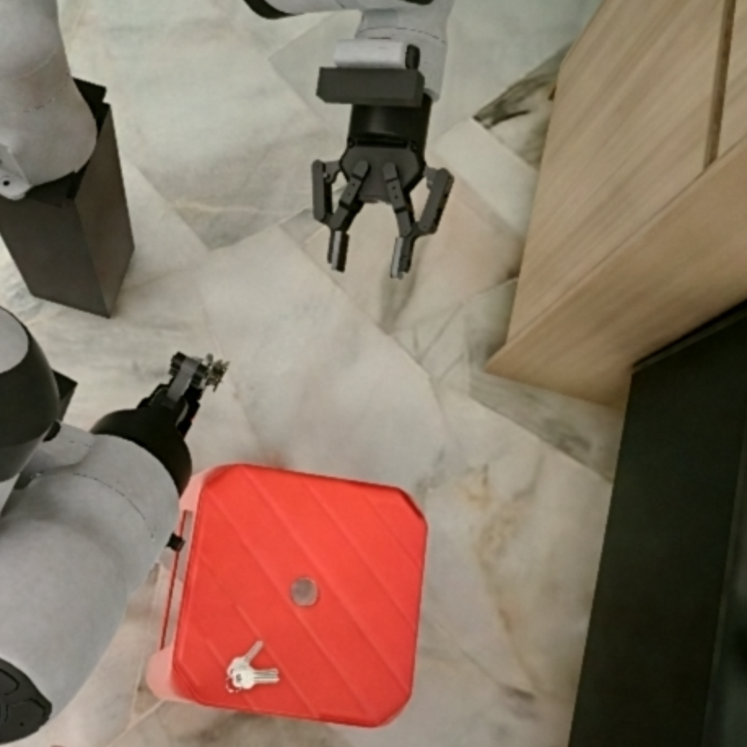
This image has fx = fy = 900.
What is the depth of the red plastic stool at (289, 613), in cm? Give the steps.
Physical size ≈ 27.7 cm
Edge pixels: (274, 715), (311, 473)
Size in pixels = sqrt((311 - 274)^2 + (715 - 473)^2) = 245 px
Distance from the camera = focal length * physical size / size in pixels = 900 * 27.7 / 245 = 101.8 cm
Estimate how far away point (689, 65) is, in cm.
105.3
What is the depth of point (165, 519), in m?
0.530
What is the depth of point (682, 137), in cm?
101.9
